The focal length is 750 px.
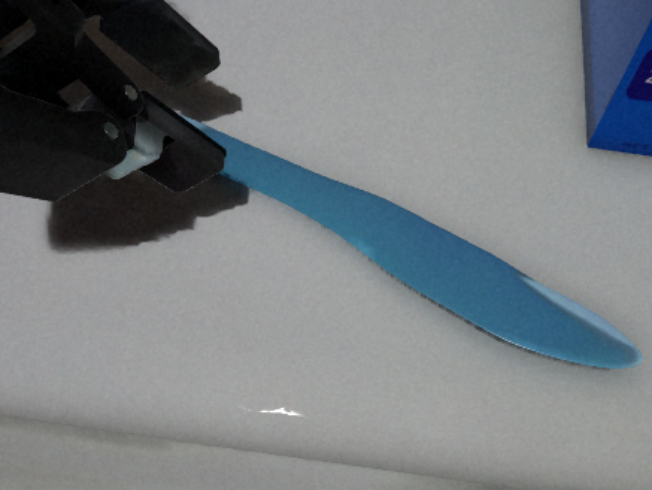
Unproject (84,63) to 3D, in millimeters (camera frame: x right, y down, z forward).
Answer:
(-62, -46, 193)

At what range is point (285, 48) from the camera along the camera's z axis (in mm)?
337

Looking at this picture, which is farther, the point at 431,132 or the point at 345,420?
the point at 431,132

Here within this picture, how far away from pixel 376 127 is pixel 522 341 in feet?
0.36

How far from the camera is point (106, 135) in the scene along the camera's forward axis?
18.9cm

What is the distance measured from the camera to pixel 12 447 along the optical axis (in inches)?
10.62

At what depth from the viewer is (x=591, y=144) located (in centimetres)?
31.3

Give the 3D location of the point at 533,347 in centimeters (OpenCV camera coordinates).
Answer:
(7.1, 3.5, 25.8)

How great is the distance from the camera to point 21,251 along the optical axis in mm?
276

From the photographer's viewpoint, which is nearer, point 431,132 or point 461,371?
point 461,371

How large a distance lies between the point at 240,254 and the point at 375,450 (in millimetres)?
86

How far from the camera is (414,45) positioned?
1.124ft

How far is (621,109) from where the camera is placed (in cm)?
29.4

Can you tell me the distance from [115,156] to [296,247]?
0.349ft

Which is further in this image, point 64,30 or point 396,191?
point 396,191

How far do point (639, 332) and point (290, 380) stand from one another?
128 millimetres

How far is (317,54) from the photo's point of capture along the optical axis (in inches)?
13.24
